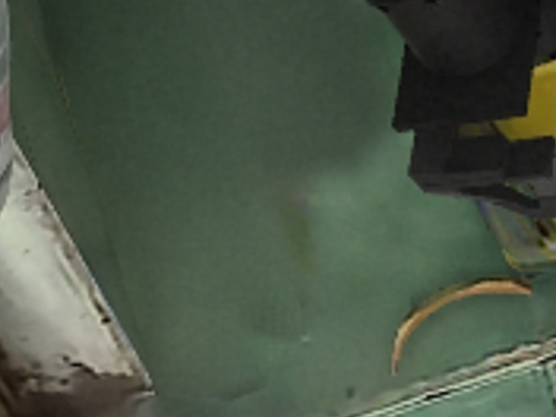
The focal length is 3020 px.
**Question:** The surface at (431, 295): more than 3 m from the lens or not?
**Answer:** Nope

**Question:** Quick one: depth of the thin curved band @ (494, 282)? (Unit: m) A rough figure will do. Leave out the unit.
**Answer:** 1.5

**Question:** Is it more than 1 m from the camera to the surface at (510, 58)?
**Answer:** Yep

